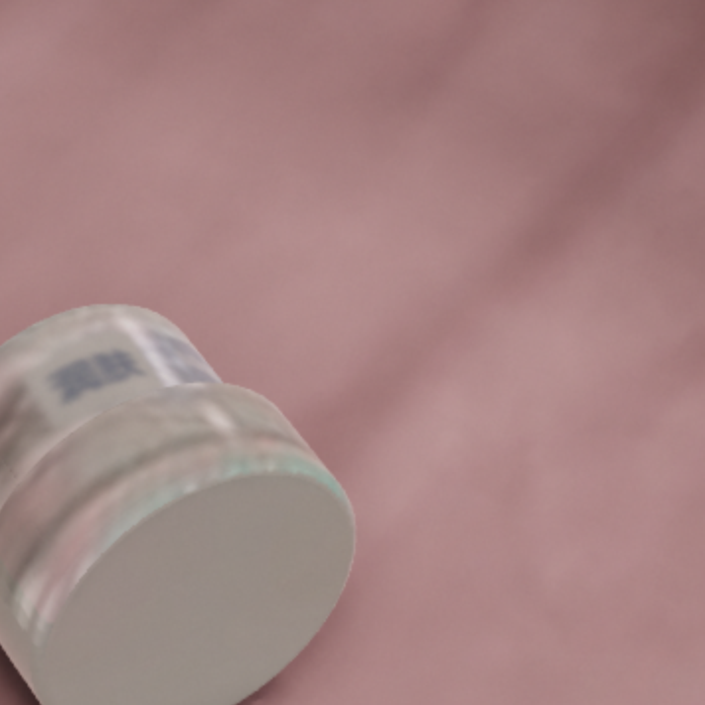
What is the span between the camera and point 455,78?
604 mm

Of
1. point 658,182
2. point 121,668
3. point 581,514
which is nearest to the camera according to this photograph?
point 121,668

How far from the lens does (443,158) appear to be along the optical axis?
591mm

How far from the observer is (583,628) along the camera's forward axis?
52.6 centimetres

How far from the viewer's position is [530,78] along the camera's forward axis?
1.988ft

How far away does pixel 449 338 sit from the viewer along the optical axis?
1.844 feet

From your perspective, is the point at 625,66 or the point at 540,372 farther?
the point at 625,66

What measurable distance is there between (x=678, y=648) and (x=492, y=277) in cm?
8.2

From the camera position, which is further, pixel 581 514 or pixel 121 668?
pixel 581 514

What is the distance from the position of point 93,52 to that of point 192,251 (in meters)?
0.052

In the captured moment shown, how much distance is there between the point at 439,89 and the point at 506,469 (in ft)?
0.291

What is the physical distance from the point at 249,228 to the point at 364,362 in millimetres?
36

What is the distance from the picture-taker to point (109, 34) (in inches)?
23.78

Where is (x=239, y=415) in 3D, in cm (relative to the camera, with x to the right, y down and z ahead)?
(-1.7, 0.9, 48.1)

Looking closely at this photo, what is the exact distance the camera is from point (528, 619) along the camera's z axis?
526 mm

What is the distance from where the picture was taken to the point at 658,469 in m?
0.549

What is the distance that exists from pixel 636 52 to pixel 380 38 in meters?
0.048

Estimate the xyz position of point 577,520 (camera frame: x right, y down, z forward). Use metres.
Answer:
(0.037, 0.028, 0.540)

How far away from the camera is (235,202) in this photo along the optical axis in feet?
1.902

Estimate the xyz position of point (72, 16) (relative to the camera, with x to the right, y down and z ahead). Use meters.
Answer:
(-0.052, -0.062, 0.606)

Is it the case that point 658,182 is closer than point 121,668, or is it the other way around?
point 121,668

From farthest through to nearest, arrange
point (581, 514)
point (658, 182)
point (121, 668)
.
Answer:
1. point (658, 182)
2. point (581, 514)
3. point (121, 668)
